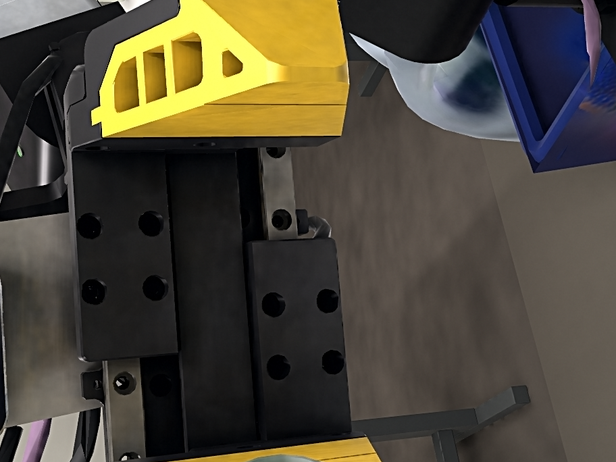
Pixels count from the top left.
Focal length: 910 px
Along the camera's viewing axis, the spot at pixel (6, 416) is 20 centimetres out.
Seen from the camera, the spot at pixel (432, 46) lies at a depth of 45 centimetres.
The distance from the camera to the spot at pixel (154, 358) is 24 centimetres.
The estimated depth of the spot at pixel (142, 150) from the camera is 23 centimetres.
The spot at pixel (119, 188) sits 22 centimetres from the camera.
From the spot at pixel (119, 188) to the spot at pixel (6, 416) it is 6 centimetres.
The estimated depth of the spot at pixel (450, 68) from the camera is 132 centimetres.
